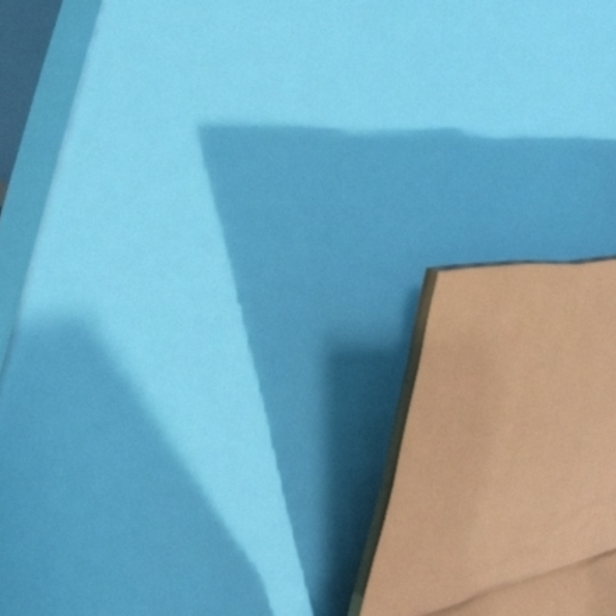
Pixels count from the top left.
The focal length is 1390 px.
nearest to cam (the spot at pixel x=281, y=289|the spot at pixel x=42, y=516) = the spot at pixel x=42, y=516
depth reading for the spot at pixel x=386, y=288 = 25.9 cm
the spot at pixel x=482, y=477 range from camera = 24.3 cm
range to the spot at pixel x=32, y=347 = 19.7 cm
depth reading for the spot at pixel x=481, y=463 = 24.1 cm
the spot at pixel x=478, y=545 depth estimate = 25.1 cm
